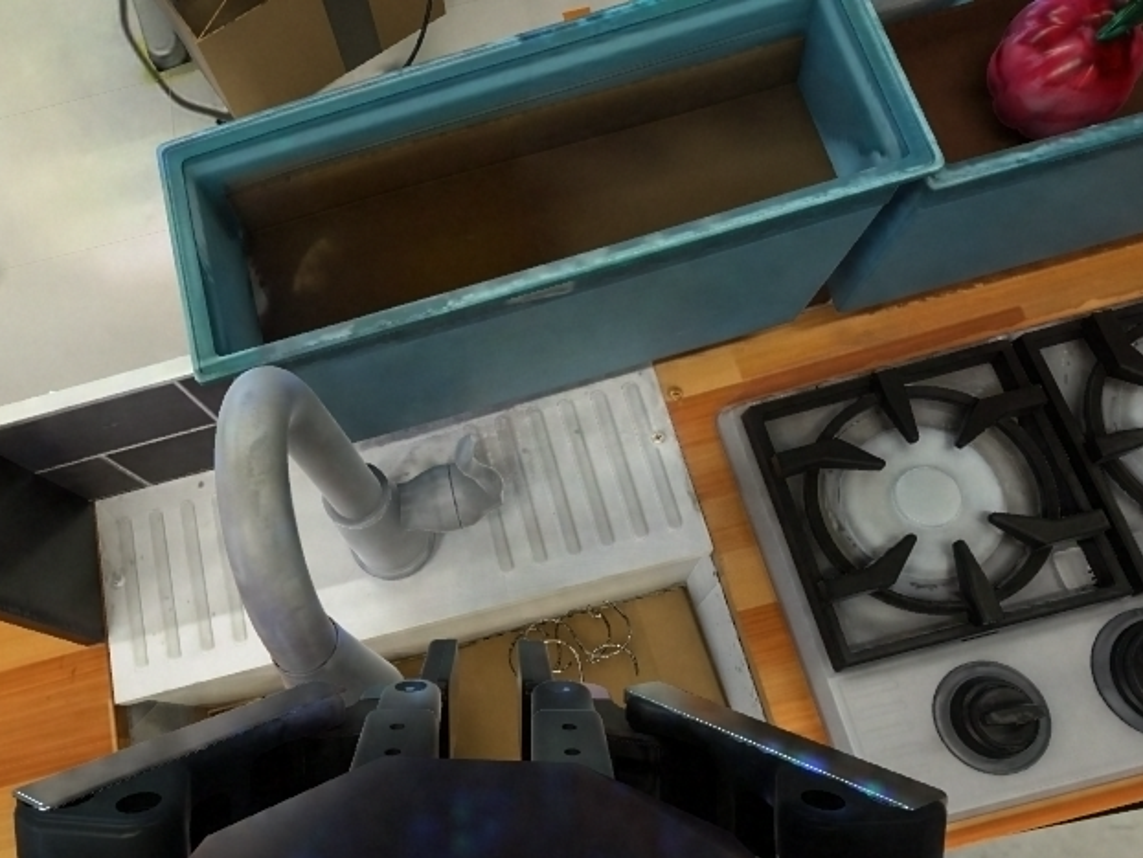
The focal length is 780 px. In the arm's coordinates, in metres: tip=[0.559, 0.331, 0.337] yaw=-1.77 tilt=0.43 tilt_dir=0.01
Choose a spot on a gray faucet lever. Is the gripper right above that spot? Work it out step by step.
Gray faucet lever: at (451, 487)
Going straight down, the gripper lands at: (538, 723)
Offset right in the image ≈ -0.032 m
Offset up in the image ≈ 0.101 m
Image right, in the arm's axes = (cos(yaw), sin(yaw)) = (cos(-1.77), sin(-1.77)) = (-0.198, -0.980)
Image up, in the arm's axes = (-sin(yaw), cos(yaw)) = (0.980, -0.198)
Move = offset right · image right + offset up · image up = -0.032 · (-0.198, -0.980) + 0.101 · (0.980, -0.198) = (0.105, 0.011) m
Goal = tip + move = (0.559, 0.331) + (0.105, 0.011) = (0.664, 0.342) m
Length of the move = √(0.105² + 0.011²) = 0.106 m
Lined up (within 0.02 m)? 0.106 ≥ 0.02, so no
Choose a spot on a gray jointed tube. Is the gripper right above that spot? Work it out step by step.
Gray jointed tube: at (388, 561)
Going straight down, the gripper lands at: (538, 723)
Offset right in the image ≈ -0.069 m
Offset up in the image ≈ 0.075 m
Image right, in the arm's axes = (cos(yaw), sin(yaw)) = (cos(-1.77), sin(-1.77)) = (-0.198, -0.980)
Image up, in the arm's axes = (-sin(yaw), cos(yaw)) = (0.980, -0.198)
Move = offset right · image right + offset up · image up = -0.069 · (-0.198, -0.980) + 0.075 · (0.980, -0.198) = (0.087, 0.053) m
Goal = tip + move = (0.559, 0.331) + (0.087, 0.053) = (0.646, 0.384) m
Length of the move = √(0.087² + 0.053²) = 0.102 m
Lined up (within 0.02 m)? 0.102 ≥ 0.02, so no
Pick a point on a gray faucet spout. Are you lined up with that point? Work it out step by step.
Gray faucet spout: at (289, 408)
Going straight down, the gripper lands at: (538, 723)
Offset right in the image ≈ -0.057 m
Offset up in the image ≈ 0.077 m
Image right, in the arm's axes = (cos(yaw), sin(yaw)) = (cos(-1.77), sin(-1.77)) = (-0.198, -0.980)
Image up, in the arm's axes = (-sin(yaw), cos(yaw)) = (0.980, -0.198)
Move = offset right · image right + offset up · image up = -0.057 · (-0.198, -0.980) + 0.077 · (0.980, -0.198) = (0.087, 0.041) m
Goal = tip + move = (0.559, 0.331) + (0.087, 0.041) = (0.646, 0.372) m
Length of the move = √(0.087² + 0.041²) = 0.096 m
Lined up (within 0.02 m)? 0.096 ≥ 0.02, so no
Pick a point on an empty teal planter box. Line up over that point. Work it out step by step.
Empty teal planter box: at (484, 188)
Going straight down, the gripper lands at: (538, 723)
Offset right in the image ≈ -0.009 m
Offset up in the image ≈ 0.206 m
Image right, in the arm's axes = (cos(yaw), sin(yaw)) = (cos(-1.77), sin(-1.77)) = (-0.198, -0.980)
Image up, in the arm's axes = (-sin(yaw), cos(yaw)) = (0.980, -0.198)
Move = offset right · image right + offset up · image up = -0.009 · (-0.198, -0.980) + 0.206 · (0.980, -0.198) = (0.204, -0.032) m
Goal = tip + move = (0.559, 0.331) + (0.204, -0.032) = (0.763, 0.299) m
Length of the move = √(0.204² + (-0.032)²) = 0.206 m
Already lined up (within 0.02 m)? 0.206 ≥ 0.02, so no
